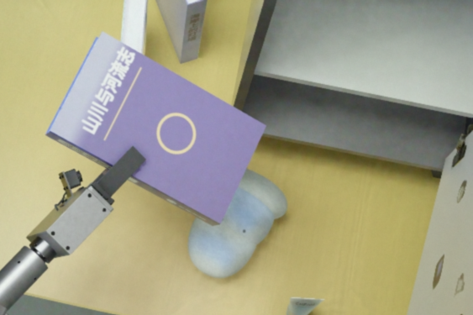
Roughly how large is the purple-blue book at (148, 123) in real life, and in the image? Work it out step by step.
Actual size ~ 27.0 cm
Edge pixels: (72, 82), (243, 175)
Apparent size = sqrt((243 - 72)**2 + (175 - 82)**2) = 195 px
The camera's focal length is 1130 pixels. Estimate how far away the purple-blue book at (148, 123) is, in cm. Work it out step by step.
Depth = focal length * actual size / apparent size = 1130 * 27.0 / 195 = 156.5 cm
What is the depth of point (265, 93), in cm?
185.7
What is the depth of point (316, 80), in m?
1.652
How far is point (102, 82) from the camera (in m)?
1.526
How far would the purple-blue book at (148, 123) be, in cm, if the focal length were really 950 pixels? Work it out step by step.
Depth = focal length * actual size / apparent size = 950 * 27.0 / 195 = 131.5 cm
